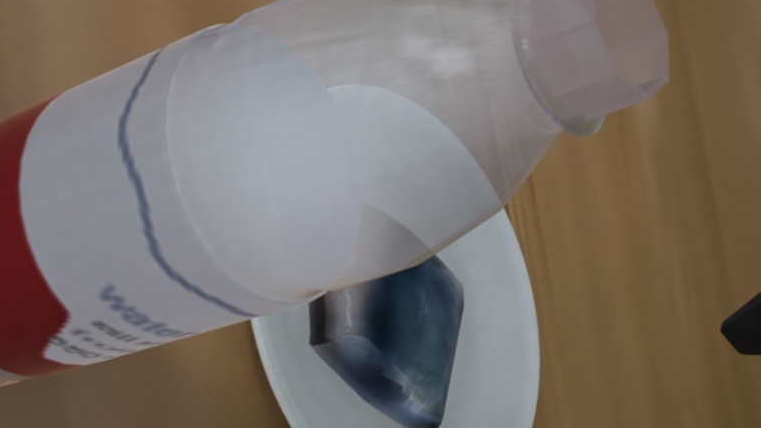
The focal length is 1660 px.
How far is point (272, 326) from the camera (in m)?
0.52
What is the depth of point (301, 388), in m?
0.52
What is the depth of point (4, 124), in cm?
39.4
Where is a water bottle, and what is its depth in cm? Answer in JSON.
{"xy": [147, 250], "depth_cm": 34.8}
